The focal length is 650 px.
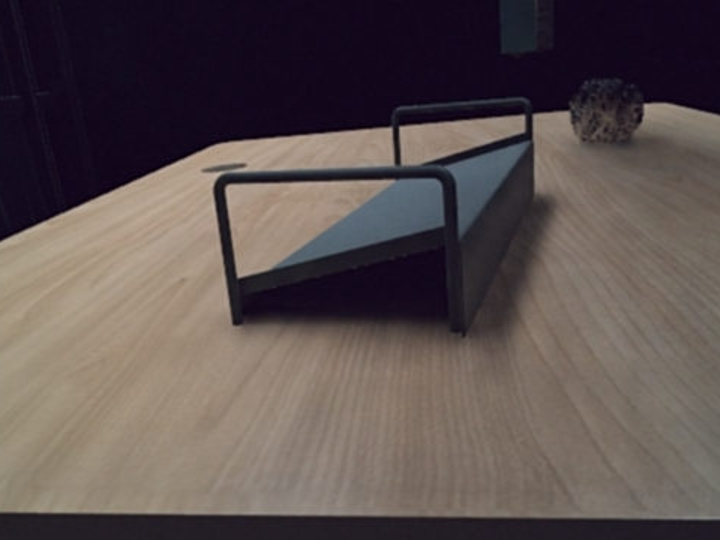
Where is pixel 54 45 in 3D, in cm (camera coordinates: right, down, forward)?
(-75.2, -55.3, 156.9)

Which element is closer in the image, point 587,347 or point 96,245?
point 587,347

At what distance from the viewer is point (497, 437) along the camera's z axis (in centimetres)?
17.0

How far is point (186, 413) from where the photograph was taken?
195mm

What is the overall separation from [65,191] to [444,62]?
1.097 metres

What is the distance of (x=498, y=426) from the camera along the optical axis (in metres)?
0.175

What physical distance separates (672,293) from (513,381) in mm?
93

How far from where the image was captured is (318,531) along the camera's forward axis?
0.148 m

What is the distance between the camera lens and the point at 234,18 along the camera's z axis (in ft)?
5.940

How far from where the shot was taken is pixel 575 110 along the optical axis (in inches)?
23.77

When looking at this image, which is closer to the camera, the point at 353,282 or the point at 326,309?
the point at 326,309

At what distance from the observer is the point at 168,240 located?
40.3cm

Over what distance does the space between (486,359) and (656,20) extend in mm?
1692

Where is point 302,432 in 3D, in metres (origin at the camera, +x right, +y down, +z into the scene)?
(-0.016, 0.045, 0.180)

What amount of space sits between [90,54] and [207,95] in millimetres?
365

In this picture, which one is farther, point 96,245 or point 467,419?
point 96,245

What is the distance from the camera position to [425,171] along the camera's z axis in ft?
0.691
